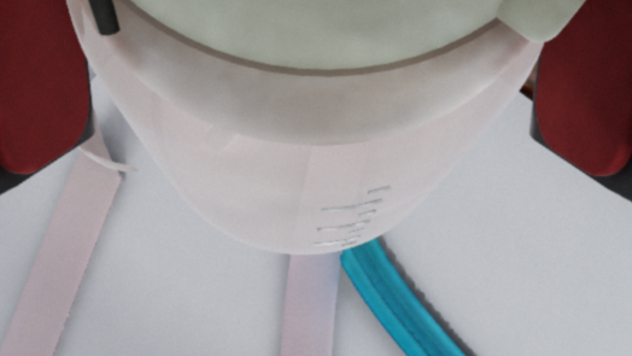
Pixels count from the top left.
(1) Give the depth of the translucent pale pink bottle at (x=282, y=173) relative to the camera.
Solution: 13.3 cm
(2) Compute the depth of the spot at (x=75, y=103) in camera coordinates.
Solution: 15.0 cm
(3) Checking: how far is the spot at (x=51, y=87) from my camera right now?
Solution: 14.1 cm
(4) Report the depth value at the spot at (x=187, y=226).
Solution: 38.3 cm
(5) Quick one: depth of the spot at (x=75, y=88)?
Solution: 14.9 cm
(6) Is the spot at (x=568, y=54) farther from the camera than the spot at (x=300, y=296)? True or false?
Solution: false
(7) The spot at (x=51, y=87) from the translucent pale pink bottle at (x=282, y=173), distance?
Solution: 4.5 cm
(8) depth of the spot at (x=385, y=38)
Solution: 9.5 cm
